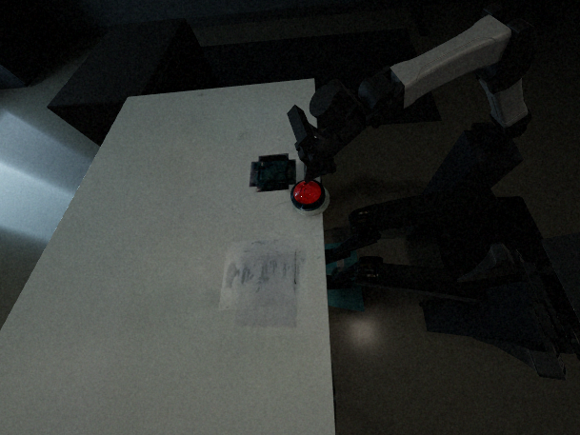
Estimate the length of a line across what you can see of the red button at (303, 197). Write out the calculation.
Actual size ≈ 11.4 cm
Edge pixels: (290, 197), (329, 197)
Apparent size = 329 - 290 = 39 px
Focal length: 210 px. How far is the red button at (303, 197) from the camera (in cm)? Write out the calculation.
Distance from the camera = focal length × actual size / apparent size = 210 × 11.4 / 39 = 61.4 cm
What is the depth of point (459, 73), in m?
0.393
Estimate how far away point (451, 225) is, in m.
0.895
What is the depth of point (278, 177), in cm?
70.4
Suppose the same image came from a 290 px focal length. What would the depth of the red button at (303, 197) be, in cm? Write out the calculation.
Distance from the camera = focal length × actual size / apparent size = 290 × 11.4 / 39 = 84.8 cm
